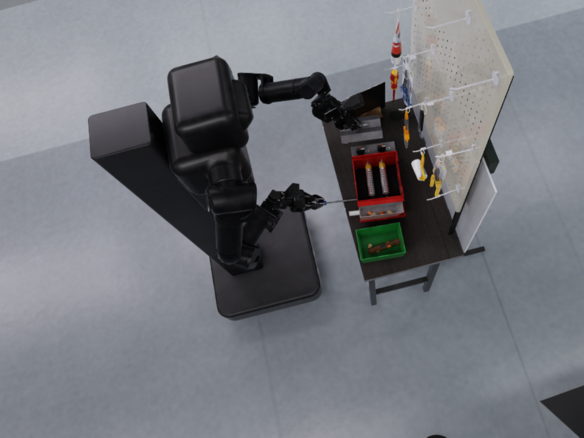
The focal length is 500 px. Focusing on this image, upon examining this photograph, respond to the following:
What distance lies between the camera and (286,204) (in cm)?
201.6

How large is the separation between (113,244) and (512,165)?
8.107 ft

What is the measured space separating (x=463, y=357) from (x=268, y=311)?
106.7 cm

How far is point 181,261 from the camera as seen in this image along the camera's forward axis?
3061 millimetres

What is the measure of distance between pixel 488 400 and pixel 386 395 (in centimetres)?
51.7

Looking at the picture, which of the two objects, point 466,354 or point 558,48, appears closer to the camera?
point 466,354

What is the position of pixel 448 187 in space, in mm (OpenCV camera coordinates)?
(555, -114, 1750)

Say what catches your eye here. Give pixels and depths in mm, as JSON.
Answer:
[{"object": "yellow pliers", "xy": [438, 171], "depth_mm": 1460}]

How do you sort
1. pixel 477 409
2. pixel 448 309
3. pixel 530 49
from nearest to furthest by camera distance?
pixel 477 409
pixel 448 309
pixel 530 49

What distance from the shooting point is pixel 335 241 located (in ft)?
9.637

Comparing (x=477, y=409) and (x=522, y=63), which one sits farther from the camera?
(x=522, y=63)

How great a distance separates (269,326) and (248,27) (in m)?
2.110

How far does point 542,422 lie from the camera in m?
2.426

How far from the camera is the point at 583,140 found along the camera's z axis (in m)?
2.882

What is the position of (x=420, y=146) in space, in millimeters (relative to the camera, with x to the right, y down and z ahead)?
(549, -312, 2121)

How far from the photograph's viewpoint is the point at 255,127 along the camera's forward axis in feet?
10.814

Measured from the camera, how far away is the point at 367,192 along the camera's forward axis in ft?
6.666

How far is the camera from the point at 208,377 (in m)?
2.797
